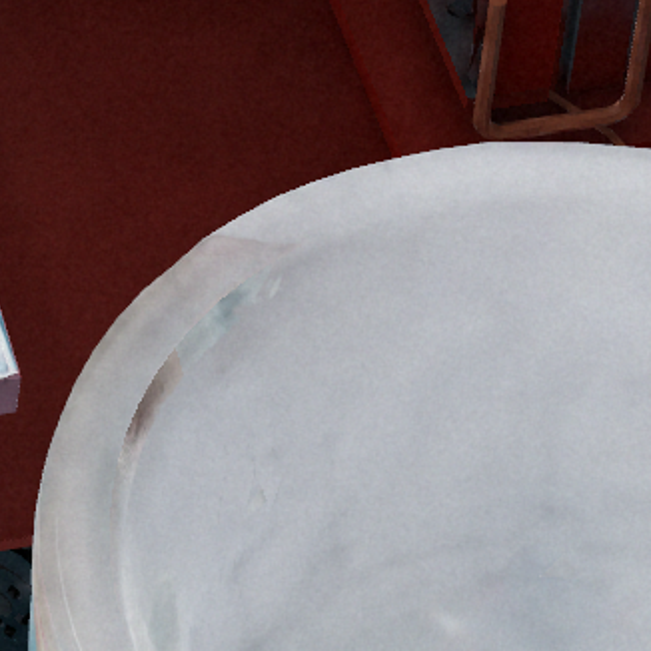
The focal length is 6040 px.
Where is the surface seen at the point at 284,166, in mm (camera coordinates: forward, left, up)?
(3358, 23, 88)

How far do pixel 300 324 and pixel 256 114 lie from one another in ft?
1.568

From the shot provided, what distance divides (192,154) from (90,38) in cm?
10.5

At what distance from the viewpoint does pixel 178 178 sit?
3.345 m

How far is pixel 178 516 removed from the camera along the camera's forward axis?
288.3cm

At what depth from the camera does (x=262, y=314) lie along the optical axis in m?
2.901

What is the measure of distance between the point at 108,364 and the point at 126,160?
526mm

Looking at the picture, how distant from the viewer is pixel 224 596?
9.715ft

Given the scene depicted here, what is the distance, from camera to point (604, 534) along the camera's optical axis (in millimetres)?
3051

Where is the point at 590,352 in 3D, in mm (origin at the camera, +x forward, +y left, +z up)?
(2990, -131, -13)

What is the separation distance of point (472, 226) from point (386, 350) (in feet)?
0.251

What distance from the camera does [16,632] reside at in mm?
3374

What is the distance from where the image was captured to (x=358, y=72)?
11.197ft

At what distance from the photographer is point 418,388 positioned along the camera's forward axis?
9.811 ft

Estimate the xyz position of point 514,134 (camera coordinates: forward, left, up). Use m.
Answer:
(3.321, -0.104, 0.105)

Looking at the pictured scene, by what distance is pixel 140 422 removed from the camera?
2828 millimetres

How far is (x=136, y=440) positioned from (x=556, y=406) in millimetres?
279

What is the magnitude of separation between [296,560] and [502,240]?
0.193m
